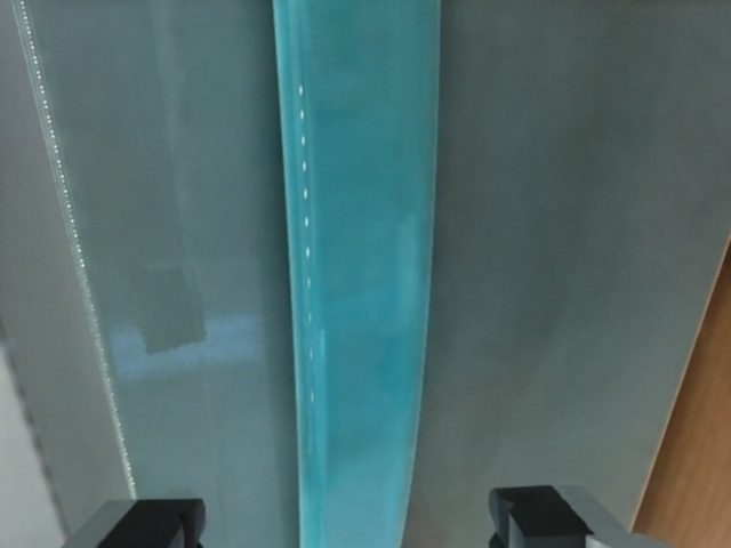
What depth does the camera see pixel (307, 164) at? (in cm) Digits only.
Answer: 6.7
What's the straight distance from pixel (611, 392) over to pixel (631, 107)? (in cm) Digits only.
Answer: 8.8
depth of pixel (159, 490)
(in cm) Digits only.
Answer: 12.0
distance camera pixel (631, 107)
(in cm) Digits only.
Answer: 11.7
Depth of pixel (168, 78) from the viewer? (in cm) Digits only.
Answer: 8.6
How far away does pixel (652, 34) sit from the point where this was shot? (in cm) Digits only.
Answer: 11.1
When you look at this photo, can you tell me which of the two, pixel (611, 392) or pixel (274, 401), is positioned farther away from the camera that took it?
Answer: pixel (611, 392)
